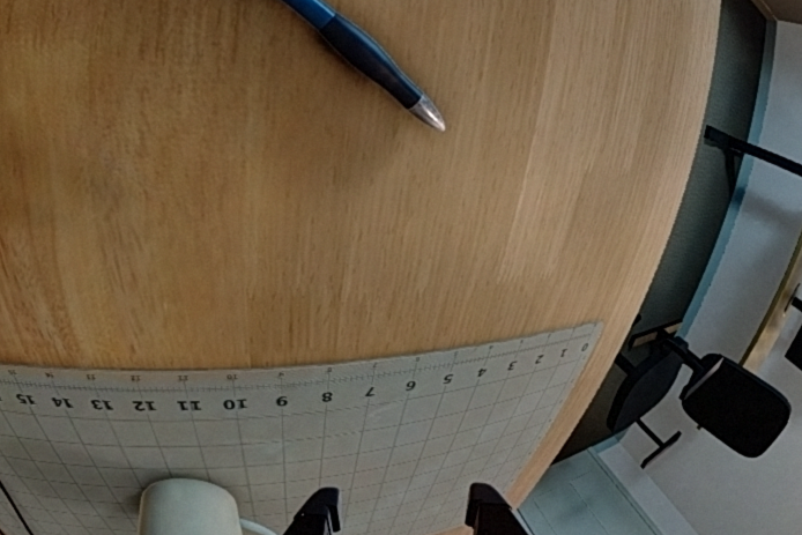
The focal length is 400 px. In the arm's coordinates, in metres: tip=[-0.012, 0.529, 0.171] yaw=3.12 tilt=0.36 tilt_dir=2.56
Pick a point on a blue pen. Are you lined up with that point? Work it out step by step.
Blue pen: at (377, 65)
Spot straight below the gripper: (313, 292)
Error right in the picture: about 0.025 m
Error up in the picture: about 0.099 m
Picture right, in the arm's axes = (cos(yaw), sin(yaw)) = (cos(3.12), sin(3.12)) = (-1.000, 0.022)
Picture up, in the arm's axes = (-sin(yaw), cos(yaw)) = (-0.022, -1.000)
Move = error right * picture right + error up * picture up = 0.025 * (-1.000, 0.022) + 0.099 * (-0.022, -1.000) = (-0.027, -0.098) m
Goal = tip + move = (-0.012, 0.529) + (-0.027, -0.098) = (-0.039, 0.431) m
Length of the move = sqrt((-0.027)^2 + (-0.098)^2) = 0.102 m
Lined up (within 0.02 m)? 0.102 >= 0.02, so no
